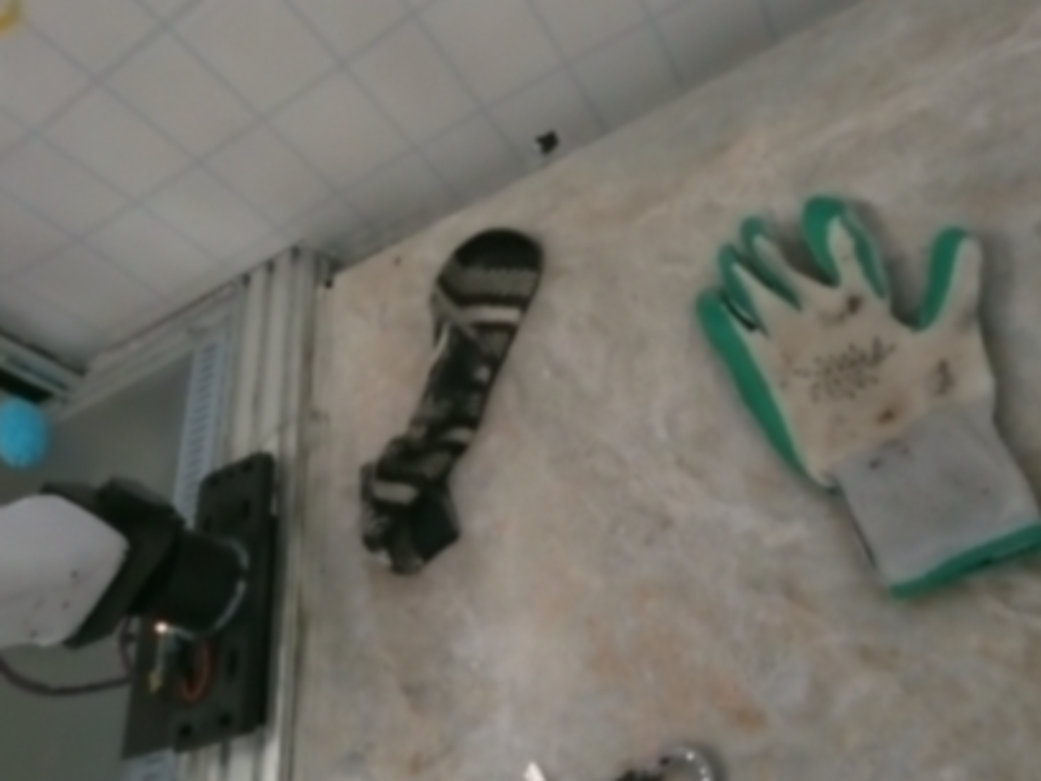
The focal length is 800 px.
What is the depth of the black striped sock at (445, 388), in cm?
54.1
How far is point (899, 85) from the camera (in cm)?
45.7
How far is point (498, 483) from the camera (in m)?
0.484
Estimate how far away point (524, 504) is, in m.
0.468
